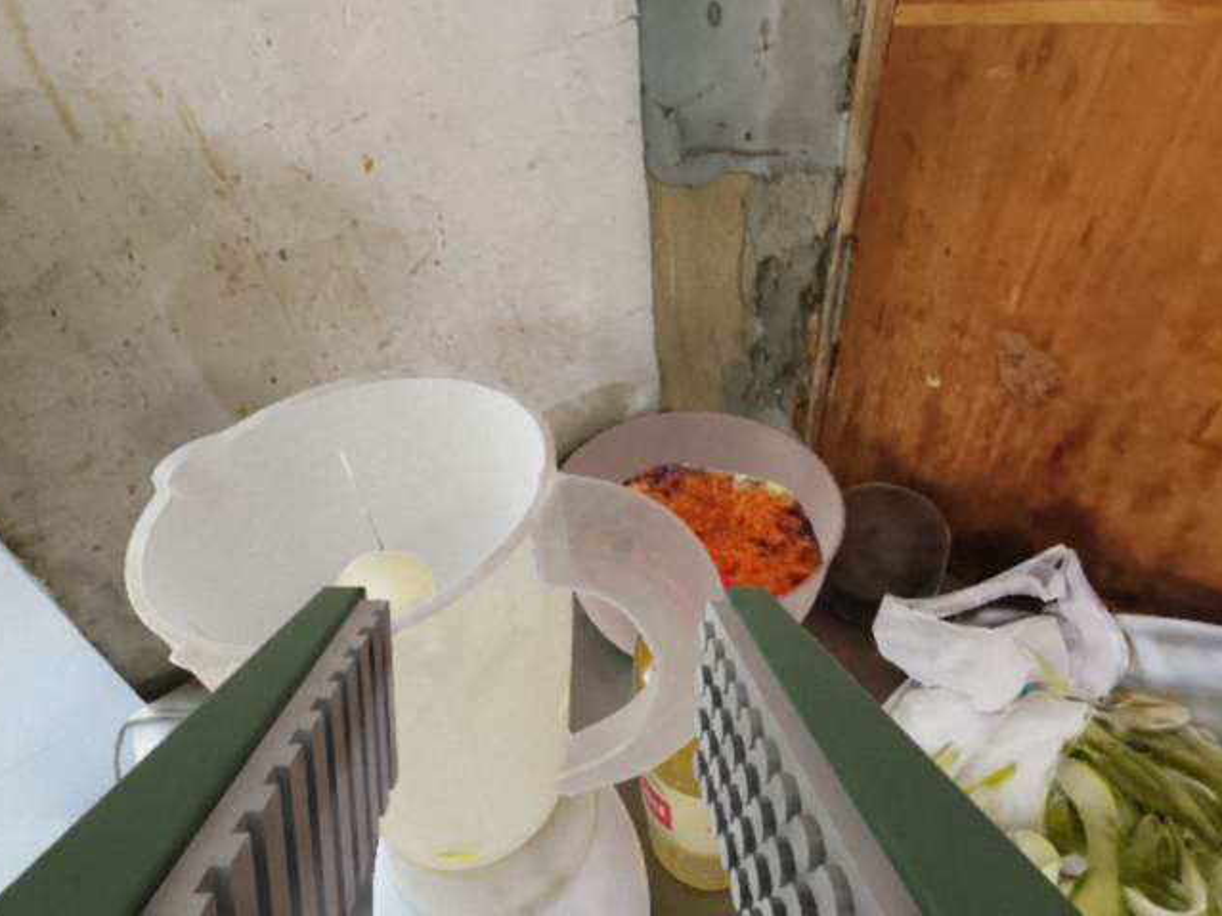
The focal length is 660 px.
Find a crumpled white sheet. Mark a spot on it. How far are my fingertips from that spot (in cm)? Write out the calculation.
Where the fingertips would meet: at (544, 695), depth ≈ 7.3 cm
Crumpled white sheet: at (981, 672), depth ≈ 42.8 cm
Ahead = object depth − fingertip depth = 42.8 − 7.3 = 35.5 cm
Right of the fingertips ≈ 27.6 cm
Down from the fingertips ≈ 11.2 cm
Distance = √(ahead² + right² + down²) = √(35.5² + 27.6² + 11.2²) = 46.3 cm
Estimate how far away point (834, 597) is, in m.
0.622
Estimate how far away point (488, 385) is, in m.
0.267
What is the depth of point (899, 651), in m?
0.463
